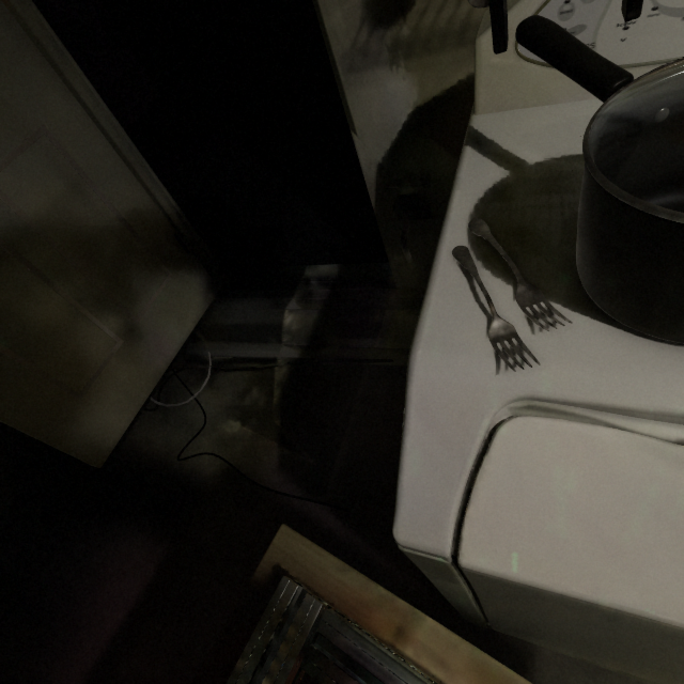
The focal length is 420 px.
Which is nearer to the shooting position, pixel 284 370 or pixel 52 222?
pixel 52 222

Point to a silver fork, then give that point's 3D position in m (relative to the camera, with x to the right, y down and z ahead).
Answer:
(523, 292), at (0.166, -0.046, 0.390)

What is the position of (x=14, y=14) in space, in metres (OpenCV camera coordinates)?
(-0.792, -0.792, 1.028)

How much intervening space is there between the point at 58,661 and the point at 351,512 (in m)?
0.966

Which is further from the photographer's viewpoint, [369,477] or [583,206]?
[369,477]

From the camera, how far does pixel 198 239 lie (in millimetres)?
1614

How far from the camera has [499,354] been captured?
35.8 centimetres

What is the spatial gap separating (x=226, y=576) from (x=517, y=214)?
125.7 centimetres

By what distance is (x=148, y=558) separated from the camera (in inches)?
53.24

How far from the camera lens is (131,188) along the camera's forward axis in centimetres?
132.8

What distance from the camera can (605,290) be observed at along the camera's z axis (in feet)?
1.094

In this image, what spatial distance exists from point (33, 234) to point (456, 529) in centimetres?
124.6

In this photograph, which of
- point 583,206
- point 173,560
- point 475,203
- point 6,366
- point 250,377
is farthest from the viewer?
point 250,377

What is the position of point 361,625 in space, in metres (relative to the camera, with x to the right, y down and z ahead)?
(0.015, 0.212, 0.317)

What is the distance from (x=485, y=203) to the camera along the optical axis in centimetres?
48.0

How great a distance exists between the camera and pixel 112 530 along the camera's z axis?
57.14 inches

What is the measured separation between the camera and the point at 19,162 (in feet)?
3.461

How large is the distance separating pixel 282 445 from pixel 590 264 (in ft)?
4.090
